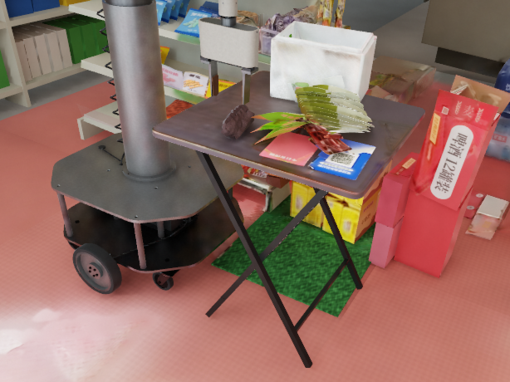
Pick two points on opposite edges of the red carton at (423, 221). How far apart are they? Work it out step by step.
True size ≈ 23.6 cm
Edge pixels: (403, 215), (458, 232)
Apparent size = √((458 − 403)² + (232 − 215)²) = 58 px
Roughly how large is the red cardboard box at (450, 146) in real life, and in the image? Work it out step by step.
True size ≈ 43.4 cm
Edge pixels: (427, 197), (480, 83)
Apparent size = √((480 − 427)² + (197 − 83)²) = 126 px
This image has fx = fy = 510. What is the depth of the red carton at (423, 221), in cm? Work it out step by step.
Distance = focal length × true size ÷ apparent size = 510 × 23.6 ÷ 58 = 207.5 cm
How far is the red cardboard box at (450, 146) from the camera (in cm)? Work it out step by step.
Distance = focal length × true size ÷ apparent size = 510 × 43.4 ÷ 126 = 175.7 cm
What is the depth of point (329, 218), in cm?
185.0
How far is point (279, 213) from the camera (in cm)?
235.1
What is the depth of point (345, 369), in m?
1.654
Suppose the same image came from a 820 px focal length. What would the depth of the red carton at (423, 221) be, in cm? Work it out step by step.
Distance = focal length × true size ÷ apparent size = 820 × 23.6 ÷ 58 = 333.7 cm
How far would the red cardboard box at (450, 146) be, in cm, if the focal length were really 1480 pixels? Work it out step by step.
Distance = focal length × true size ÷ apparent size = 1480 × 43.4 ÷ 126 = 509.8 cm
